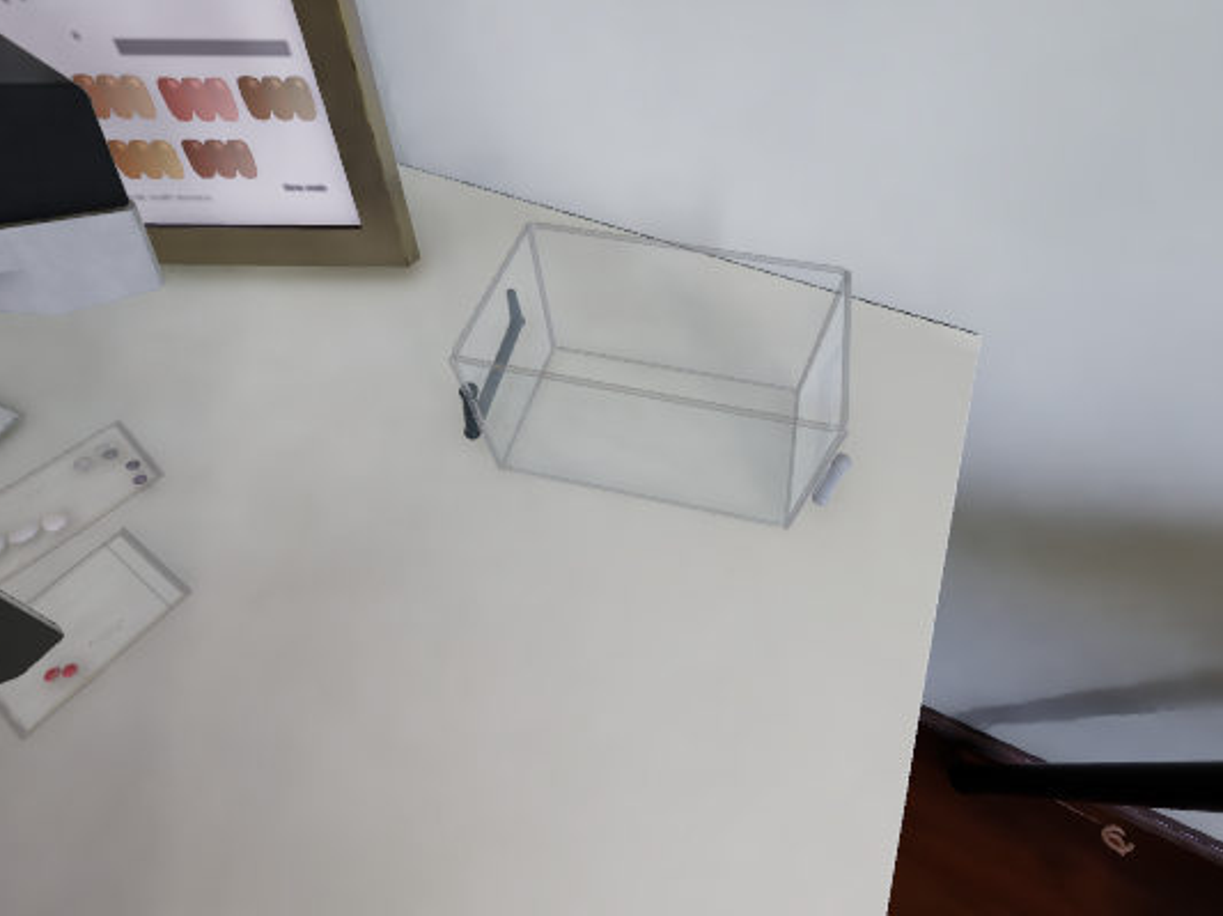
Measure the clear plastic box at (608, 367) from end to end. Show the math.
Actual size ≈ 14.2 cm
Edges: (455, 344), (848, 403)
Size in the image = √((848 − 455)² + (403 − 344)²) = 397 px
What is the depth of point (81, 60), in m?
0.245
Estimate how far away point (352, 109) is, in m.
0.250
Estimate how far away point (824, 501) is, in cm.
19.4
